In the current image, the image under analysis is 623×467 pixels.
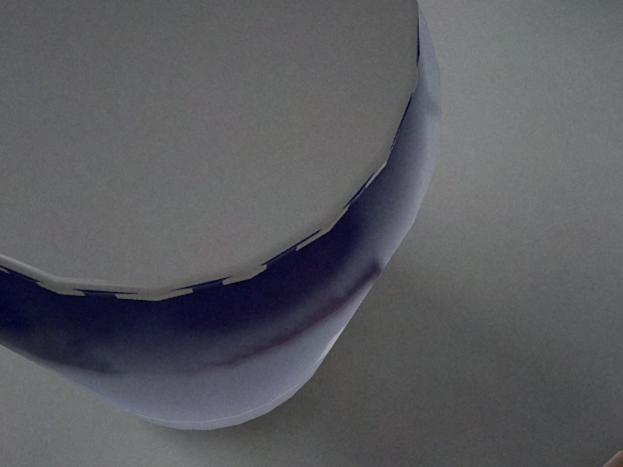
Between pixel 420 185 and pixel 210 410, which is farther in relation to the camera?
pixel 210 410

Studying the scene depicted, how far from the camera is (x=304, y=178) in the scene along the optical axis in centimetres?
7.3

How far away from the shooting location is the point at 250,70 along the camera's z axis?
76 mm

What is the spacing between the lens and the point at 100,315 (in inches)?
2.88

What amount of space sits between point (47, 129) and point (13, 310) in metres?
0.02

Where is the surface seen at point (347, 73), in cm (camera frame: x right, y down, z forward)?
(0.3, -1.5, 7.7)

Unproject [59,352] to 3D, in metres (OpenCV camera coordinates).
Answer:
(-0.025, 0.012, 0.079)

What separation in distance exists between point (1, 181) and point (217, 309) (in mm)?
22

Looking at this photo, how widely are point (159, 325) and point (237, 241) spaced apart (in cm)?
1.1

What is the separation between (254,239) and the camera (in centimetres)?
7.1

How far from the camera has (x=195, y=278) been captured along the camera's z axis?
70 millimetres

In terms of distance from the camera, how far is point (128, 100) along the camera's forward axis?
0.07 meters

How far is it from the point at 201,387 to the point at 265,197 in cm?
3.3

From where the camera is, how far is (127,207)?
7.1 centimetres

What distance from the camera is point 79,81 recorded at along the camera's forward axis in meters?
0.07

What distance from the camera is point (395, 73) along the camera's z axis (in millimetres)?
77

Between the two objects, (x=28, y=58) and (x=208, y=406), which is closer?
(x=28, y=58)

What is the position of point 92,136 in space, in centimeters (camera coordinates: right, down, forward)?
(-2.0, -0.9, 7.3)

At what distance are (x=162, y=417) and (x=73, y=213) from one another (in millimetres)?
76

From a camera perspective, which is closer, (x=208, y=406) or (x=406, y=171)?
(x=406, y=171)
